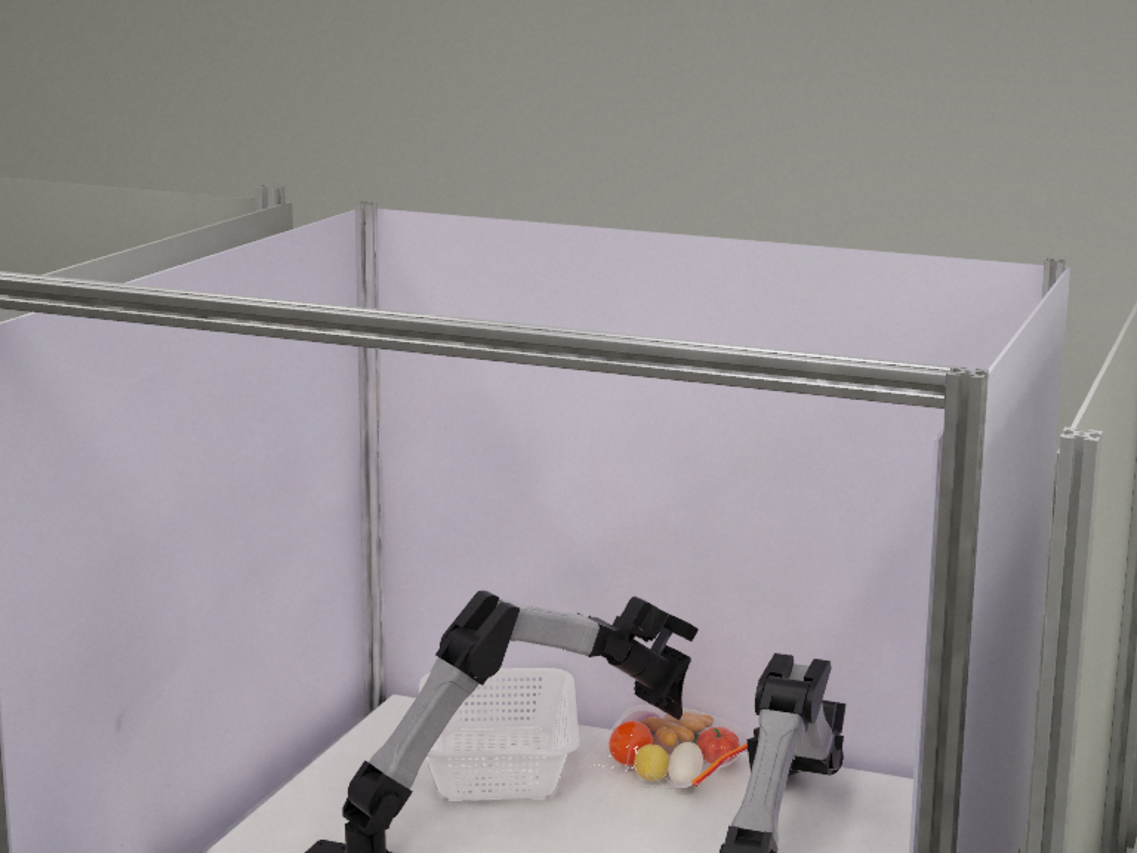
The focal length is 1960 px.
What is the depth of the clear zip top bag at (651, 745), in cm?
339.8
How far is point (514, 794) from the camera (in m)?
3.291
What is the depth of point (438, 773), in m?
3.261
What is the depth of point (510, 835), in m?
3.179
